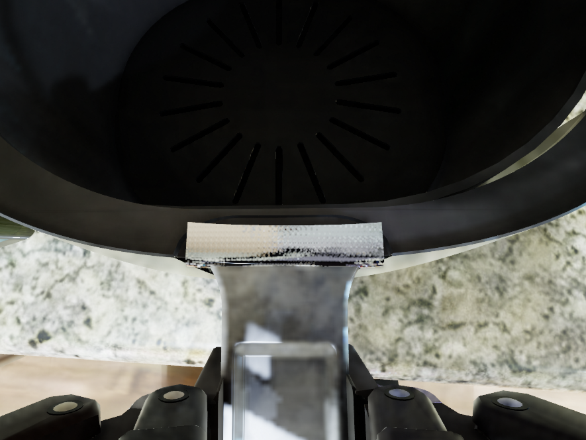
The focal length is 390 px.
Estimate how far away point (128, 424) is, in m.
0.07
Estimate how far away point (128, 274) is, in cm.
26.0
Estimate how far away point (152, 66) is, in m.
0.25
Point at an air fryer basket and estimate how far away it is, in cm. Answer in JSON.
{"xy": [277, 76], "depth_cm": 24.6}
